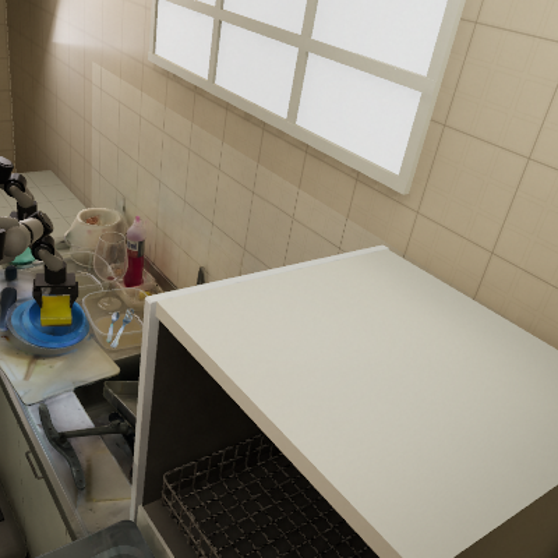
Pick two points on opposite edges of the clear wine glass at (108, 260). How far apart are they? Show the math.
Actual span ≈ 10.3 cm
Edge pixels: (93, 260), (128, 260)
Apparent span = 128 - 93 = 35 px
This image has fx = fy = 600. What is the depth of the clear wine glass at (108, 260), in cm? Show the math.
Distance from the camera = focal length * actual span / apparent span = 600 * 10.3 / 35 = 176.6 cm
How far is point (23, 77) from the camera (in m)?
2.896
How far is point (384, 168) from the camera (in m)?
1.121
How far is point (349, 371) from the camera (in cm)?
77.0
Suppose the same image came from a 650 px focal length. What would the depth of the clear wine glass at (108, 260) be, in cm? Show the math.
Distance from the camera = focal length * actual span / apparent span = 650 * 10.3 / 35 = 191.3 cm
